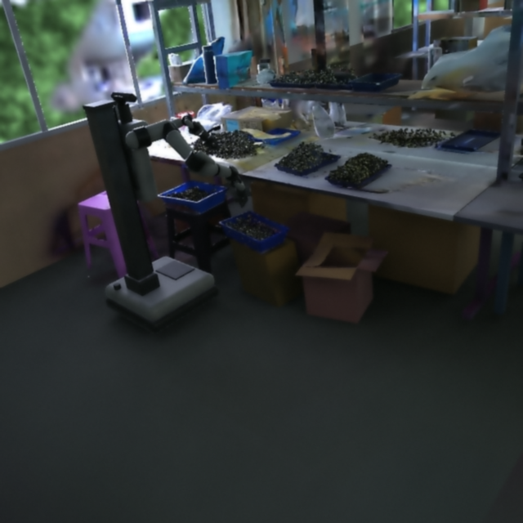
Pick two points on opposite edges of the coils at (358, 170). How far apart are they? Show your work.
Physical span: about 13.7 cm
Endpoints: (351, 158), (365, 180)
Apparent span = sqrt((365 - 351)^2 + (180 - 158)^2) = 26 px
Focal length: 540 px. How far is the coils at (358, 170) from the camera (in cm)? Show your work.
Distance = focal length * physical span / apparent span = 540 * 13.7 / 26 = 284.5 cm
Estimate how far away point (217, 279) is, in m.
3.461
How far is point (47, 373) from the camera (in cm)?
278.2
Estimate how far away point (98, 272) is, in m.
3.731
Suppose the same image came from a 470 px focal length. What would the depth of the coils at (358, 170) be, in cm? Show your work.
Distance = focal length * physical span / apparent span = 470 * 13.7 / 26 = 247.7 cm
